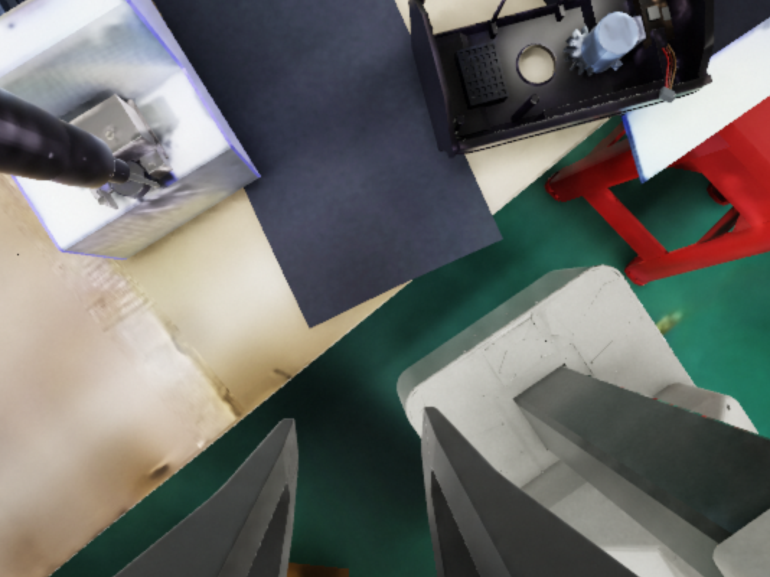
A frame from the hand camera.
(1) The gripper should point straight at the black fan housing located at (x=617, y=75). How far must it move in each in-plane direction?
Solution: Needs 8 inches to the right and 3 inches up to point at the black fan housing located at (x=617, y=75).
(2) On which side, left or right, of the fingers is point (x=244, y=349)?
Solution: Pretty sure it's left.
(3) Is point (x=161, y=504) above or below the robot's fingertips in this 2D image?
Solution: Point (x=161, y=504) appears below the robot's fingertips in the 2D image.
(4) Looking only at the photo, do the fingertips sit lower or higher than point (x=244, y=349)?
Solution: In the photo, the fingertips appear lower than point (x=244, y=349).
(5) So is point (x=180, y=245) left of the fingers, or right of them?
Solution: I'm going with left.
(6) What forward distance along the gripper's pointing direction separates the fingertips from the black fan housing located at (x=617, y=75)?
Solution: About 11 inches along the axis.
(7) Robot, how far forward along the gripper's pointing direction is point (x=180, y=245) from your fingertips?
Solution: Roughly 10 inches.
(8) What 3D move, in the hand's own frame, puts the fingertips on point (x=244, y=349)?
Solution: Measured from the fingertips in gripper coordinates, point (x=244, y=349) lies 4 inches to the left, 5 inches down and 8 inches forward.
